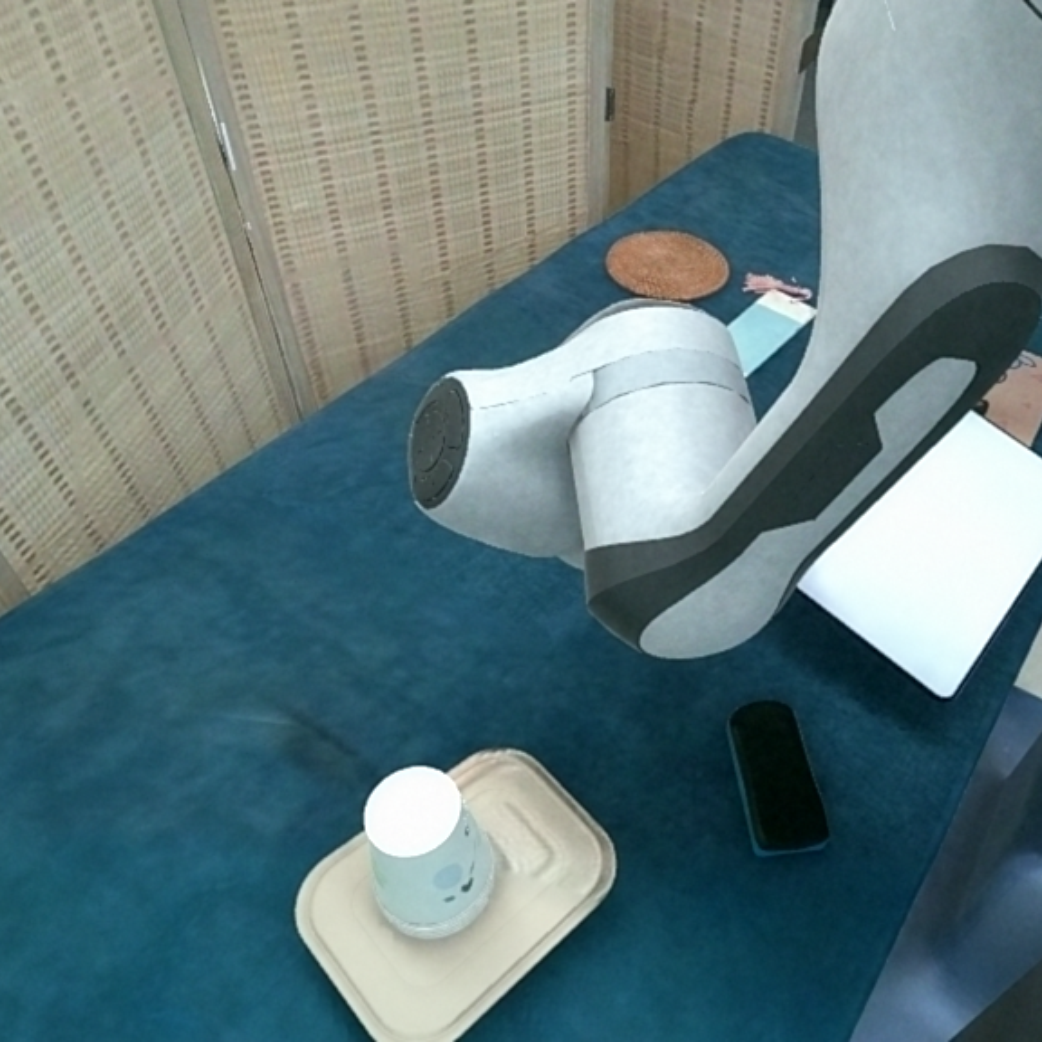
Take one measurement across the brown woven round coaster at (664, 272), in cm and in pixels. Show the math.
Real span ≈ 15.1 cm
Edges: (606, 265), (726, 265)
Span in the image = 726 - 606 = 120 px
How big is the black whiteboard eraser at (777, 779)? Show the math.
Real span ≈ 11.4 cm
Edges: (760, 702), (794, 851)
Span in the image = √((794 - 760)² + (851 - 702)²) = 153 px
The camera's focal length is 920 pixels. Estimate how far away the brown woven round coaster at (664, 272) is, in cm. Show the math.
Distance from the camera = focal length · real span / span in the image = 920 · 15.1 / 120 = 115.8 cm
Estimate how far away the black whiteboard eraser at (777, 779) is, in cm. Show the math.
Distance from the camera = focal length · real span / span in the image = 920 · 11.4 / 153 = 68.5 cm
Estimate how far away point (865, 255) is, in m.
0.299
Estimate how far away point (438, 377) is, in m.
0.977
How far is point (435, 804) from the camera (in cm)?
50.4
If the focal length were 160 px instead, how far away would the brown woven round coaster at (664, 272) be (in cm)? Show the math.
Distance from the camera = focal length · real span / span in the image = 160 · 15.1 / 120 = 20.1 cm
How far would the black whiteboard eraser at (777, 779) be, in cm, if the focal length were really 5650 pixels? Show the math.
Distance from the camera = focal length · real span / span in the image = 5650 · 11.4 / 153 = 421.0 cm
